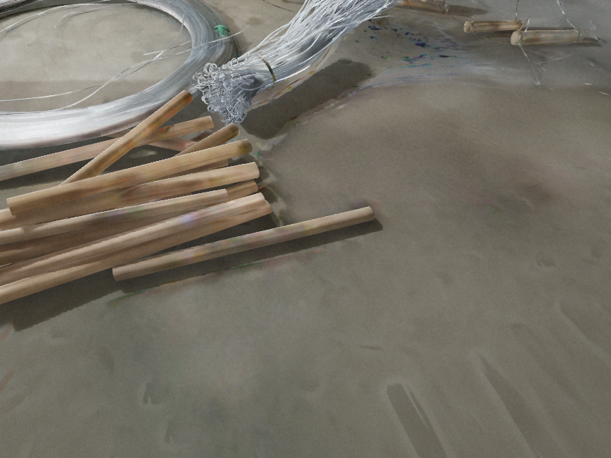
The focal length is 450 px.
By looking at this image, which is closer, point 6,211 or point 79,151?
point 6,211

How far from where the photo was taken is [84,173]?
16.14 inches

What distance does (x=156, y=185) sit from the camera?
15.65 inches

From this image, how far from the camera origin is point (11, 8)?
2.090 ft

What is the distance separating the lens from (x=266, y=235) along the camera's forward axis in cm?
39.3

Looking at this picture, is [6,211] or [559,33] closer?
[6,211]

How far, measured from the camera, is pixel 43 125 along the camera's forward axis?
44.6 centimetres

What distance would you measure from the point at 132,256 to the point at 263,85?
0.250 m

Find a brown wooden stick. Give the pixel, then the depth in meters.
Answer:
(164, 260), 0.370 meters

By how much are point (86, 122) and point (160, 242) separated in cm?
17.4

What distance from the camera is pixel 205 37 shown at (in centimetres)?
58.4

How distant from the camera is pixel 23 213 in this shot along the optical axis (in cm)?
35.9

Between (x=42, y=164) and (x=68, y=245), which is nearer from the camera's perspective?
(x=68, y=245)

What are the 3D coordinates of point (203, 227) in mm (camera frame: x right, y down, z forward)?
(-90, -2, 392)

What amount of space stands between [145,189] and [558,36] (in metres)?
0.617

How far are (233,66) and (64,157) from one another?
0.199m

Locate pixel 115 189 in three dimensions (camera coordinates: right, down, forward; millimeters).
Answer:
(-167, -34, 388)

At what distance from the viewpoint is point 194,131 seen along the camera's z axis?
1.537ft

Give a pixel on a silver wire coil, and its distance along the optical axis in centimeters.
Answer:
(212, 28), 60.0 centimeters
